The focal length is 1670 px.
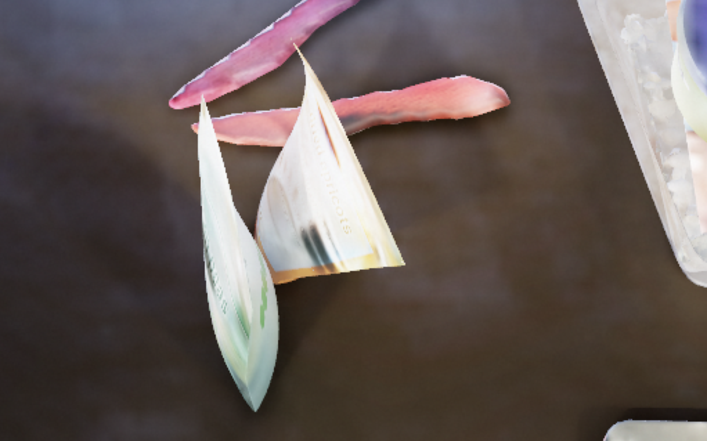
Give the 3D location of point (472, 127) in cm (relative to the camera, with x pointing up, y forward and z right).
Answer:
(5.0, 90.4, 6.5)

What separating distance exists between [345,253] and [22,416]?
0.702 ft

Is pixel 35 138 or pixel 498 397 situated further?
pixel 35 138

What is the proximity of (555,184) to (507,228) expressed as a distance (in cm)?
3.7

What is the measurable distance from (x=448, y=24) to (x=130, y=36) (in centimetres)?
17.7

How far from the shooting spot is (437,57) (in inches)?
36.20

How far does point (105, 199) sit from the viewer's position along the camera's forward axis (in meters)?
0.893

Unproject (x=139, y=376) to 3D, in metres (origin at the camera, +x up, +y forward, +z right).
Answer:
(-0.080, 0.858, -0.110)

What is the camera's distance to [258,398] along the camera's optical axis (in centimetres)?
83.0

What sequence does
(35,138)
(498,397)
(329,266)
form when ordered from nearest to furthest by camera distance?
(329,266)
(498,397)
(35,138)

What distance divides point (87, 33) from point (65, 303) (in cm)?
15.8

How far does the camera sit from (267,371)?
82.4cm

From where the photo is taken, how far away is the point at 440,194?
89.1 centimetres

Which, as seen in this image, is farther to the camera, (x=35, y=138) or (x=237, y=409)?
(x=35, y=138)

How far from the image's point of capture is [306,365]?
85.9 centimetres

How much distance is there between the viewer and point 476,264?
877 mm

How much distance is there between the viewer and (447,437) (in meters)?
0.844
